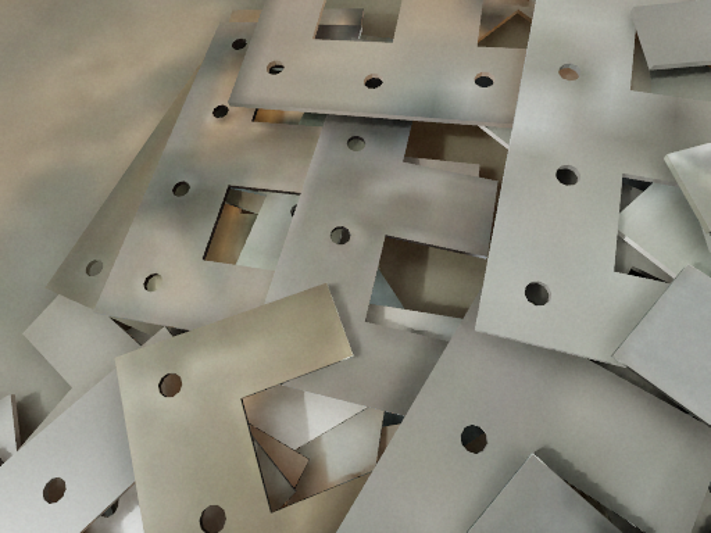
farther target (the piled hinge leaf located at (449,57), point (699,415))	the piled hinge leaf located at (449,57)
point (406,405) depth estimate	8.8 centimeters
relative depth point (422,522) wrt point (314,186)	-3.3 centimeters
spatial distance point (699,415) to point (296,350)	7.3 centimeters
